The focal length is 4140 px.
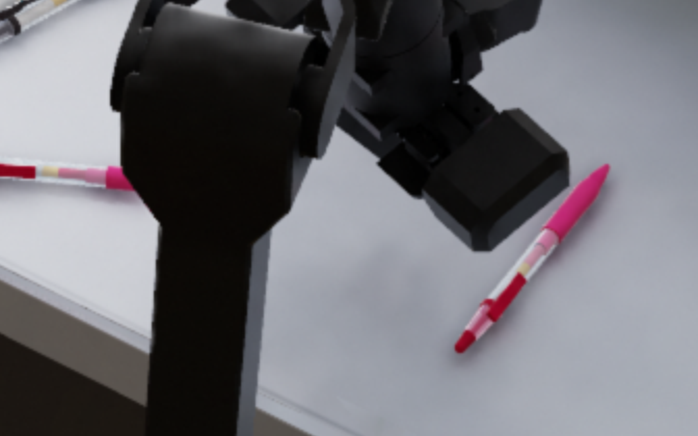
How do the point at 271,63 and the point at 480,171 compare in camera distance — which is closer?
the point at 271,63

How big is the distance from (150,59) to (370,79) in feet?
1.114

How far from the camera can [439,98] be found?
1942mm

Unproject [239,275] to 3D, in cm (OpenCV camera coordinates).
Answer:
(-4.3, 2.2, 162.6)

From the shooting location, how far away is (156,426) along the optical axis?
169.1 centimetres

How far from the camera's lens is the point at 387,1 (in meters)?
1.840

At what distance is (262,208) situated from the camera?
5.229 feet

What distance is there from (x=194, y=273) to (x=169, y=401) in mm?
73

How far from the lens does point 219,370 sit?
1.662 m

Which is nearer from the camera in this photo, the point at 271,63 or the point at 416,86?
the point at 271,63

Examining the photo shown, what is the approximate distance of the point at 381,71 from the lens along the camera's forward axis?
1.899 metres

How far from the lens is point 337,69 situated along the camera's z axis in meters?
1.579

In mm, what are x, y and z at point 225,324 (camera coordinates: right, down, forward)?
(-49, 42, 1645)

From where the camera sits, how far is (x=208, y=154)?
62.13 inches

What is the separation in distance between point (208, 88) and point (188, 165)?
0.121ft

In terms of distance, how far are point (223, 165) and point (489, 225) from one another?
0.352 metres
